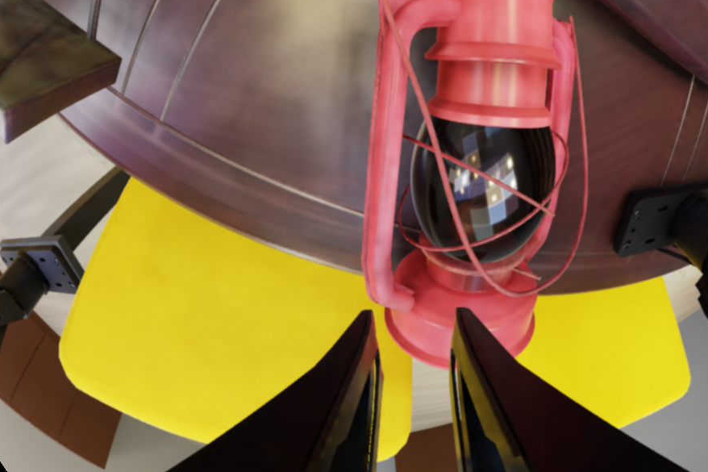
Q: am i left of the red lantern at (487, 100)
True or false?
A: true
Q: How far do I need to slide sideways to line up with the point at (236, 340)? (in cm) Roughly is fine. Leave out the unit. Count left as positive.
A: +17
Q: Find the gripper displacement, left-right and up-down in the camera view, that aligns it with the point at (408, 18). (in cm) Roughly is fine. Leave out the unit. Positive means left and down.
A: [+0, -9]
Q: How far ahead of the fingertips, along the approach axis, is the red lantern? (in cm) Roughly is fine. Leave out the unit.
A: 8
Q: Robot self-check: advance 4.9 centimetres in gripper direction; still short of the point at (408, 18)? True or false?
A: true
